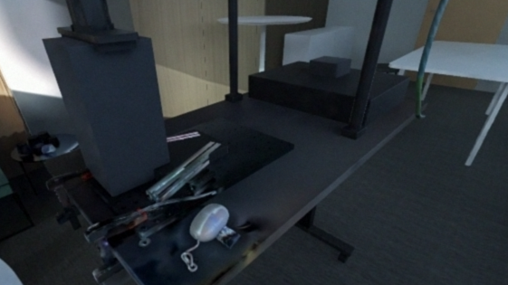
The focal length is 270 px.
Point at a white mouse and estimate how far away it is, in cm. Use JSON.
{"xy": [211, 215], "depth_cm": 47.6}
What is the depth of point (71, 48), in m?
0.409
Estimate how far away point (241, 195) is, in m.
0.570
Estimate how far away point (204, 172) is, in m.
0.582
